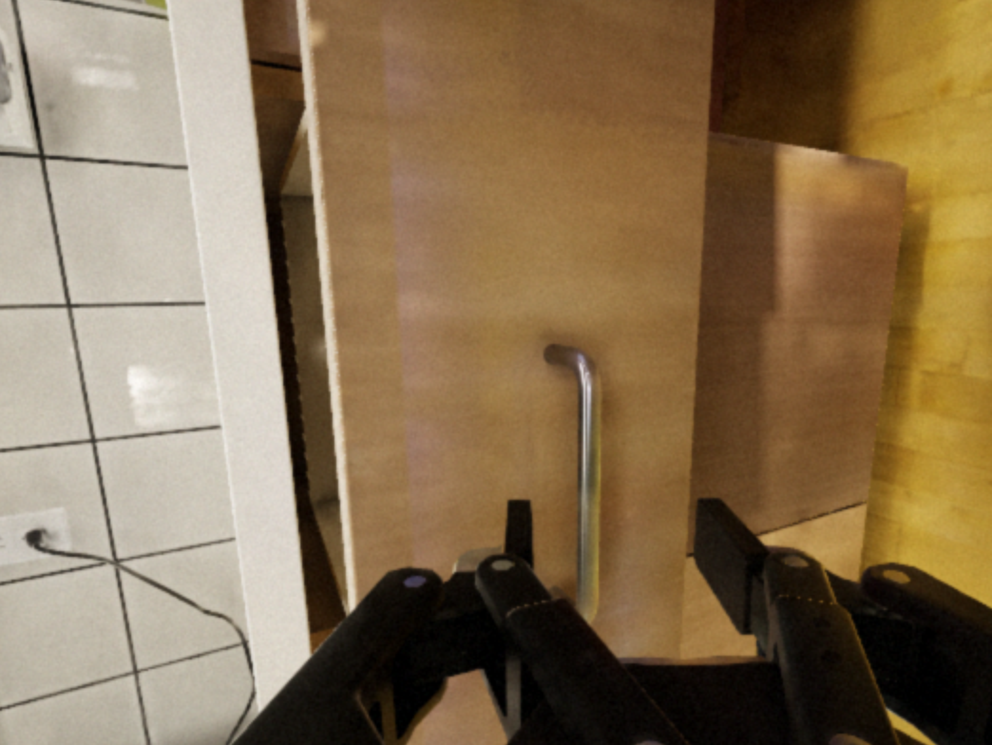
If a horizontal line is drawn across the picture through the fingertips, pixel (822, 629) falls below it.
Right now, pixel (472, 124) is 13.7 cm from the gripper tips.
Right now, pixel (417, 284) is 10.0 cm from the gripper tips.
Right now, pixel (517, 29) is 16.4 cm from the gripper tips.
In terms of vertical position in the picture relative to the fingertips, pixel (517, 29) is further up.
